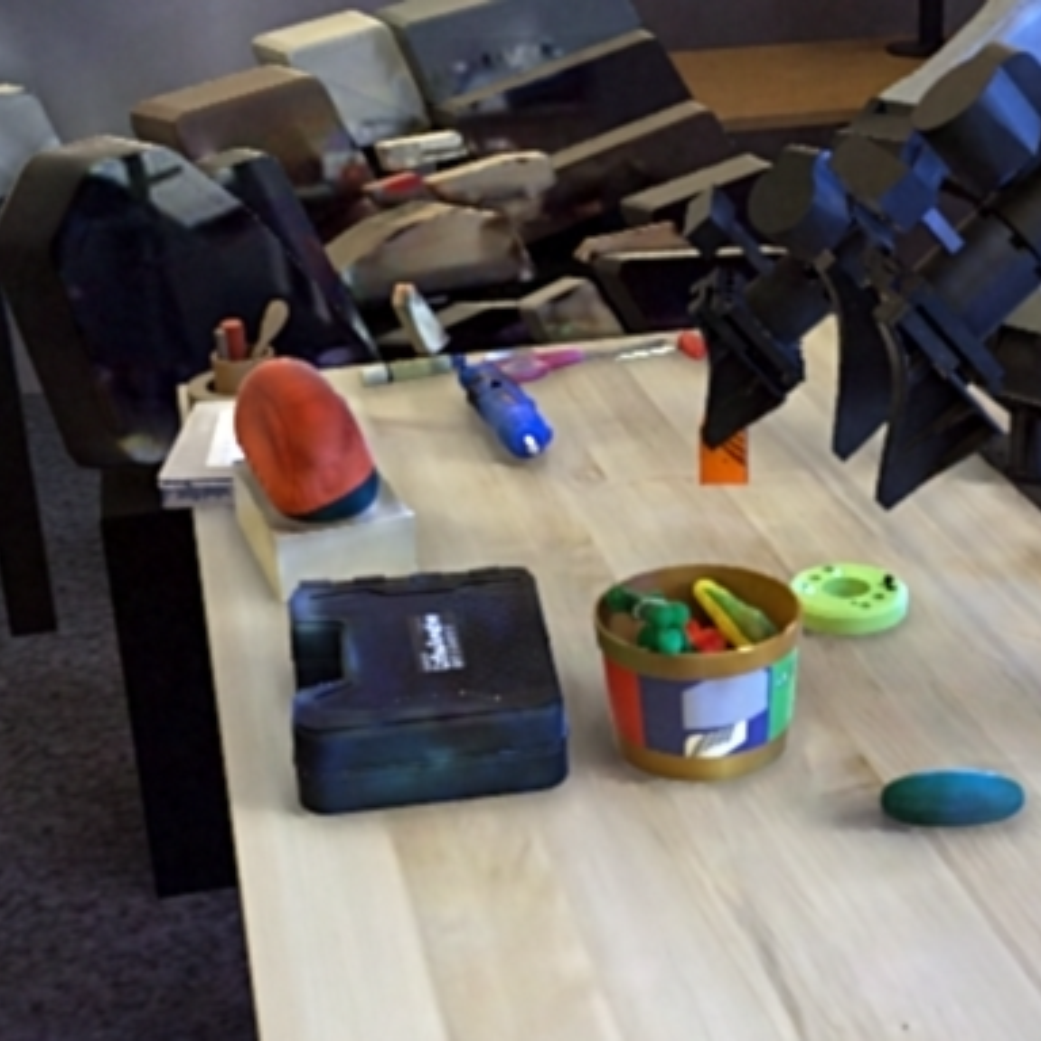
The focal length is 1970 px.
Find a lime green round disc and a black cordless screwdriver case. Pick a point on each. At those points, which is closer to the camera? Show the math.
Lime green round disc: at (825, 605), depth ≈ 147.3 cm
Black cordless screwdriver case: at (467, 654), depth ≈ 132.7 cm
Depths: 132.7 < 147.3
Closer to the camera: black cordless screwdriver case
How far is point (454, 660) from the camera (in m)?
1.317
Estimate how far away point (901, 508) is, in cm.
168.9
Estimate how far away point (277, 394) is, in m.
1.560
